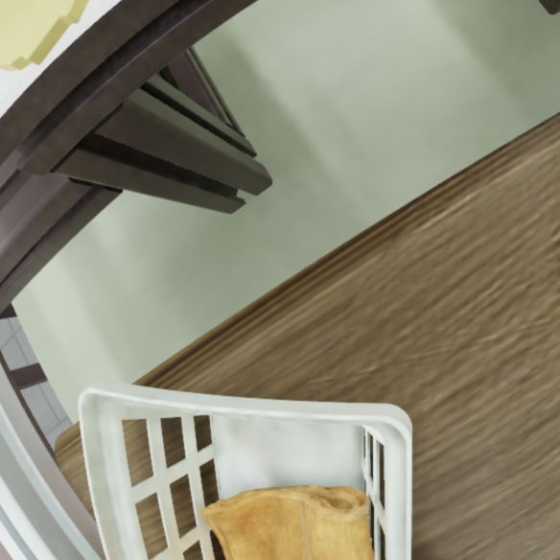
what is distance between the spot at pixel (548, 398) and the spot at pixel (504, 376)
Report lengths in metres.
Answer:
Approximately 0.021 metres.
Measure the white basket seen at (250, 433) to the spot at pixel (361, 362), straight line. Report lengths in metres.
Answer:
roughly 0.056 metres
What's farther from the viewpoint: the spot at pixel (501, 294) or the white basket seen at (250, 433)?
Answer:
It would be the white basket seen at (250, 433).
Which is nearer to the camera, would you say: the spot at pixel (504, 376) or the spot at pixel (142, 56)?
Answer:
Pretty sure it's the spot at pixel (142, 56).
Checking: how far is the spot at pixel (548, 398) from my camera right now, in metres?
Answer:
That's 0.155 metres.
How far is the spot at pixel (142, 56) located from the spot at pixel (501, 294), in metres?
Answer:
It comes to 0.148 metres.
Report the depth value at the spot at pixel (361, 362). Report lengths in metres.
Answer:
Looks like 0.175 metres.
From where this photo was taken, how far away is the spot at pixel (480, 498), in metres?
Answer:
About 0.164 metres.
